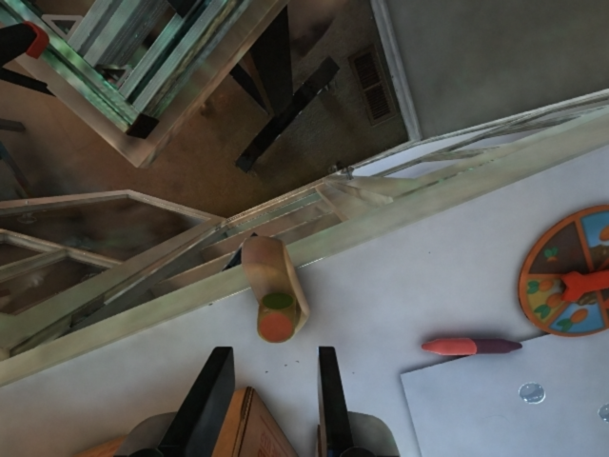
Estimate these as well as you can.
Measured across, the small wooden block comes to 1.8 centimeters.
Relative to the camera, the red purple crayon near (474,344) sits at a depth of 15.6 centimeters.
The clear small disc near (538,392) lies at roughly 16.6 centimeters from the camera.
